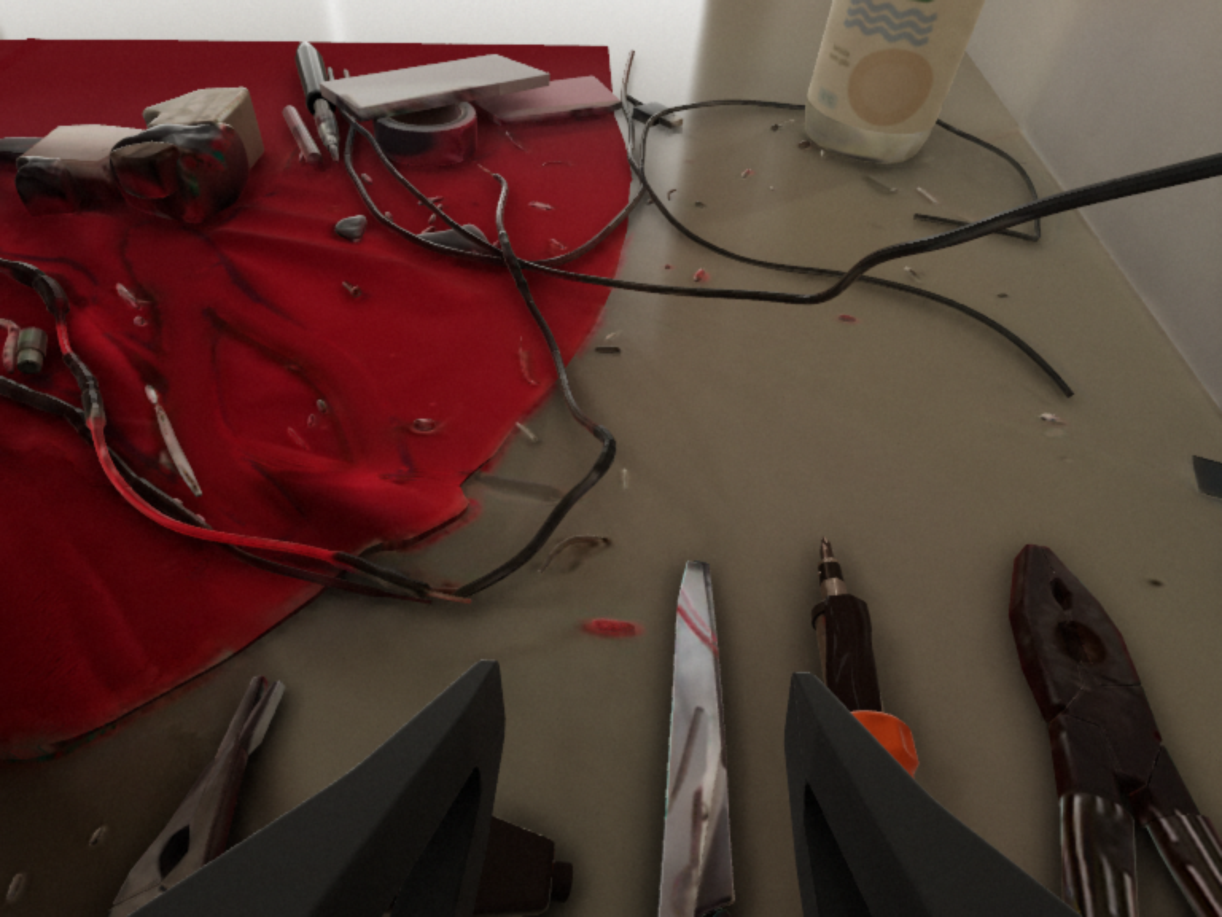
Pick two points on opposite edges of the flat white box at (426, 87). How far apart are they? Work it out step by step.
Real span ≈ 13.3 cm
Opposite edges: (333, 103), (537, 69)
Span in pixels = √((537 - 333)² + (103 - 69)²) = 207 px
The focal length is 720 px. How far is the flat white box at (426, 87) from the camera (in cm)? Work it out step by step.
Depth = focal length · real span / span in pixels = 720 · 13.3 / 207 = 46.3 cm
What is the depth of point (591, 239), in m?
0.372
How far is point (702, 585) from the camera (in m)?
0.233
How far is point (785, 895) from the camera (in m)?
0.182
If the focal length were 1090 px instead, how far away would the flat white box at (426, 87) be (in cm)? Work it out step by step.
Depth = focal length · real span / span in pixels = 1090 · 13.3 / 207 = 70.0 cm
